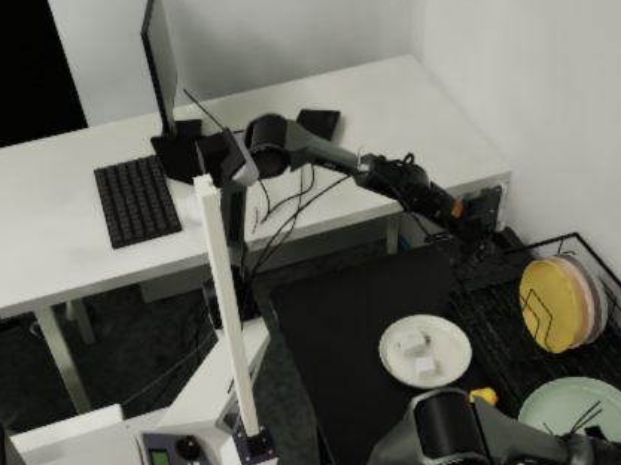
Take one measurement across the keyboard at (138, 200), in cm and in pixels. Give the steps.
Physical size: about 15.8 cm
Opposite edges: (103, 210), (169, 192)
Size in the image = sqrt((169 - 103)^2 + (210 - 192)^2) = 68 px
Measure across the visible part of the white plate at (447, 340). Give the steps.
Physical size: about 18.5 cm
Opposite edges: (380, 351), (472, 351)
Size in the image = 472 - 380 = 92 px
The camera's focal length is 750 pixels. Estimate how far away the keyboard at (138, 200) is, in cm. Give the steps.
Depth = focal length * physical size / size in the image = 750 * 15.8 / 68 = 174.3 cm
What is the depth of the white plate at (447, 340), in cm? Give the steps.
Depth = focal length * physical size / size in the image = 750 * 18.5 / 92 = 150.8 cm
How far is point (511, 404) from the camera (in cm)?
142.1
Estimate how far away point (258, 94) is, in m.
2.076
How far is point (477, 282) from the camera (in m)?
1.668
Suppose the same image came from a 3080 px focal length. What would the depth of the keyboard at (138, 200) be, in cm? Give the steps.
Depth = focal length * physical size / size in the image = 3080 * 15.8 / 68 = 715.6 cm
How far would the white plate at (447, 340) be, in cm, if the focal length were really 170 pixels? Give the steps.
Depth = focal length * physical size / size in the image = 170 * 18.5 / 92 = 34.2 cm
